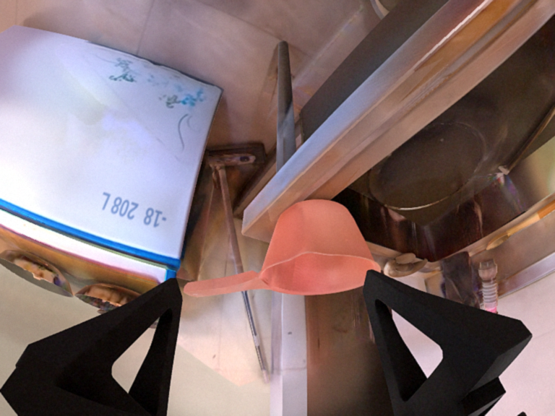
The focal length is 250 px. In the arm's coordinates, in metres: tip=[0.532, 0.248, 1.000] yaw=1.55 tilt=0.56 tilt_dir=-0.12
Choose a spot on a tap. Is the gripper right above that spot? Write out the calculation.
Tap: pixel (488, 297)
Where the gripper would land: above the image
Error right in the image ~ 0.379 m
Error up in the image ~ -0.222 m
Image right, in the arm's axes = (cos(yaw), sin(yaw)) = (cos(1.55), sin(1.55)) = (0.021, 1.000)
Image up, in the arm's axes = (-sin(yaw), cos(yaw)) = (-1.000, 0.021)
Move = error right * image right + error up * image up = 0.379 * (0.021, 1.000) + (-0.222) * (-1.000, 0.021) = (0.230, 0.374) m
Goal = tip + move = (0.532, 0.248) + (0.230, 0.374) = (0.762, 0.622) m
Length of the move = sqrt(0.230**2 + 0.374**2) = 0.439 m
Lined up (within 0.02 m)? 0.439 >= 0.02, so no
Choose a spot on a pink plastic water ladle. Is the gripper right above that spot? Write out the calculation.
Pink plastic water ladle: pixel (314, 232)
Where the gripper would land: above the image
Error right in the image ~ 0.043 m
Error up in the image ~ -0.119 m
Image right, in the arm's axes = (cos(yaw), sin(yaw)) = (cos(1.55), sin(1.55)) = (0.021, 1.000)
Image up, in the arm's axes = (-sin(yaw), cos(yaw)) = (-1.000, 0.021)
Move = error right * image right + error up * image up = 0.043 * (0.021, 1.000) + (-0.119) * (-1.000, 0.021) = (0.120, 0.041) m
Goal = tip + move = (0.532, 0.248) + (0.120, 0.041) = (0.652, 0.289) m
Length of the move = sqrt(0.120**2 + 0.041**2) = 0.127 m
Lined up (within 0.02 m)? 0.127 >= 0.02, so no
